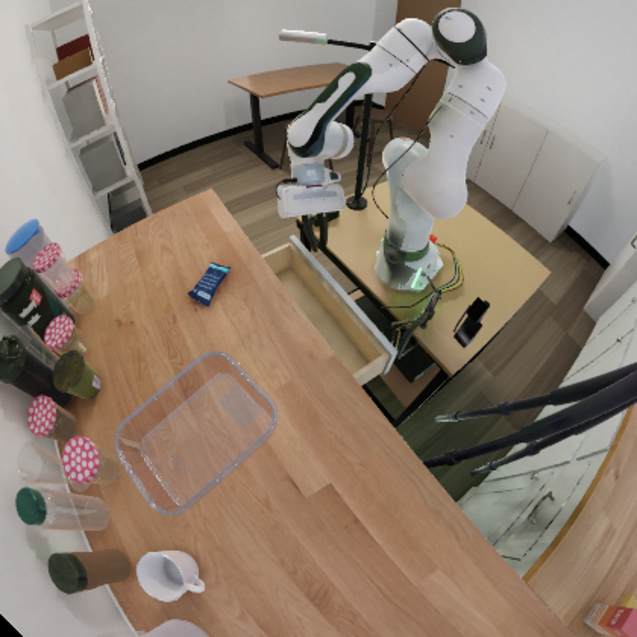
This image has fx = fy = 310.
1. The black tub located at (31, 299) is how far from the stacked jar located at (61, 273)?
9.9 centimetres.
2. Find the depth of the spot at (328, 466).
49.6 centimetres.
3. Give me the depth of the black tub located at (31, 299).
47.3 centimetres.
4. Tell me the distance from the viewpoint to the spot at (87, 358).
59.2 centimetres.
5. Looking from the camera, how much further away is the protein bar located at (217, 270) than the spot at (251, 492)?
23.6 centimetres.
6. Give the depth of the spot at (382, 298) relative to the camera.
85.1 centimetres.
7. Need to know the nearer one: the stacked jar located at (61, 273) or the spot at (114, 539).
The spot at (114, 539).
